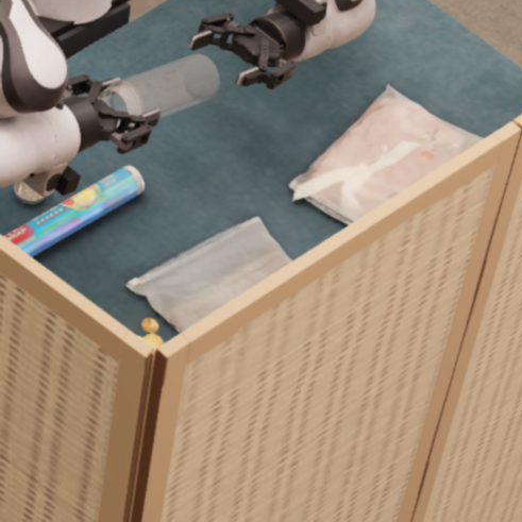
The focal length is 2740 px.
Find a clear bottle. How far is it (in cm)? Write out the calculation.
Pixel: (184, 72)
Opposite edges: (152, 69), (168, 114)
Span in the image = sqrt((168 - 152)^2 + (114 - 69)^2) = 48 px
True span ≈ 6.6 cm
Depth = focal length * true span / span in the image = 2740 * 6.6 / 48 = 376.8 cm
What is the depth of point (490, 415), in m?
3.390
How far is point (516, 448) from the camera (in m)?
3.553
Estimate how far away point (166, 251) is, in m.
3.971
